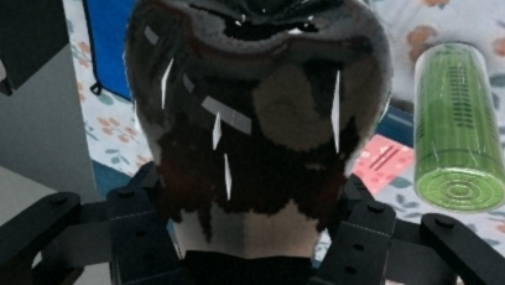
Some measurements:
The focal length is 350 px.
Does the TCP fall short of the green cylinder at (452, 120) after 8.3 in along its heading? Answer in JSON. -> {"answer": false}
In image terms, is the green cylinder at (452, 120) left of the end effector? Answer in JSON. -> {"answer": false}
